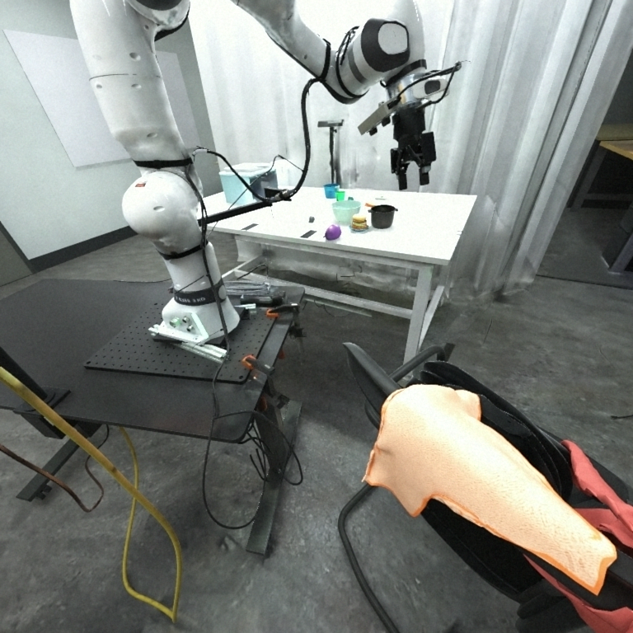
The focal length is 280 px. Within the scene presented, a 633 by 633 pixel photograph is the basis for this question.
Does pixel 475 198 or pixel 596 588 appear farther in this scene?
pixel 475 198

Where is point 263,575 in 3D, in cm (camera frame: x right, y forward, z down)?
(-18.0, 93.9, 87.8)

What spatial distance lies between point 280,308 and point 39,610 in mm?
1272

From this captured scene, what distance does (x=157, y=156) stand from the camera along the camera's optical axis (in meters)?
0.542

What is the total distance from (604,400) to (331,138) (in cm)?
210.2

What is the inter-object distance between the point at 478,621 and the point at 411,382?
2.860 ft

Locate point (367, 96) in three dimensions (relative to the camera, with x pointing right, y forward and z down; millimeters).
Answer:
(325, 1779, -1410)

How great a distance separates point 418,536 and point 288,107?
2.600 m

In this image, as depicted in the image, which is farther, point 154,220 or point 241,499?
point 241,499

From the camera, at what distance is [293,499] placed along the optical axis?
1.118 m

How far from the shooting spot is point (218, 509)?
1108 millimetres

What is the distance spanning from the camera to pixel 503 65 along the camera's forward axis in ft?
4.913

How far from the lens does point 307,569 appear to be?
0.944 m

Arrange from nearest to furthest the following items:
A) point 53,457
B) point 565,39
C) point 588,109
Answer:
point 53,457 < point 565,39 < point 588,109

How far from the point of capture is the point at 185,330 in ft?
2.419

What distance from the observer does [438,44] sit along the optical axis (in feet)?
4.926

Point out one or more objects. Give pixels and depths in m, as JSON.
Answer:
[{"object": "green bowl", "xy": [346, 209], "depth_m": 1.343}, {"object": "black pot", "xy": [377, 218], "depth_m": 1.273}, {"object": "peach towel", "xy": [444, 455], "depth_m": 0.286}]

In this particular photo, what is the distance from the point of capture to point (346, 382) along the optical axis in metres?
1.586
